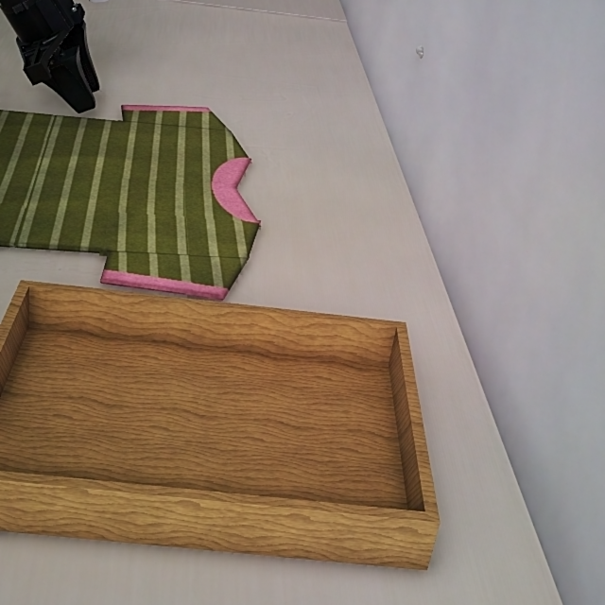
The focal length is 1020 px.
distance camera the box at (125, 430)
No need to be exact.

68 cm

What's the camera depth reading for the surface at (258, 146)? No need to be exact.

113 cm

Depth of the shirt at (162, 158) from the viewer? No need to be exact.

105 cm

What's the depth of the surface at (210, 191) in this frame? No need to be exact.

100 cm

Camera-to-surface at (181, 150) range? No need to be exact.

108 cm

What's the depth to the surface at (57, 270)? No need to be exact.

85 cm

